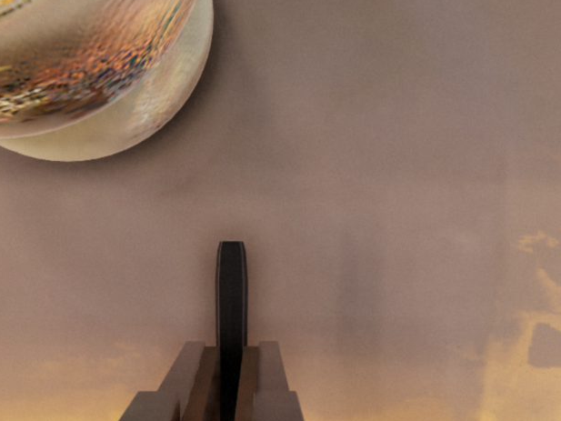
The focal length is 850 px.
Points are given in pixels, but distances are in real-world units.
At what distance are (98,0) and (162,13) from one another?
1.4 cm

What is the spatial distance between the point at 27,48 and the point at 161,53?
27 mm

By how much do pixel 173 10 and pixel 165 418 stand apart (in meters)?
0.06

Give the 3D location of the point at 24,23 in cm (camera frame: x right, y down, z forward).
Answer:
(-3.4, -2.5, 11.3)

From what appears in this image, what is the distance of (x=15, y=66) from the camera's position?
0.12 m

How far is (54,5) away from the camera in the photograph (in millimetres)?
114

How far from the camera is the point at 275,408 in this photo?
4.48 inches

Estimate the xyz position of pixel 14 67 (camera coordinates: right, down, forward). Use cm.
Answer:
(-3.6, -1.9, 11.6)

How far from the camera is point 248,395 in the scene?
0.14 metres

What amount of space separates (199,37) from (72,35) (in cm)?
6.4

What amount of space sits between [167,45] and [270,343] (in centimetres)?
6.2

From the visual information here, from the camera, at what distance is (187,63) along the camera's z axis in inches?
6.96

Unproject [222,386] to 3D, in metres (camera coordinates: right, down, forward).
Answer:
(-0.011, 0.035, 0.167)

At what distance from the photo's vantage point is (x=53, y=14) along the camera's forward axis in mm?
114

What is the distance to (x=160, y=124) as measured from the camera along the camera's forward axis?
18.8 centimetres

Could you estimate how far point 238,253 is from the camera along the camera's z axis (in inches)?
6.66

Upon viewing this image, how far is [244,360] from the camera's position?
15.7 cm

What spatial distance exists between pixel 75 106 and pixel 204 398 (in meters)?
0.05
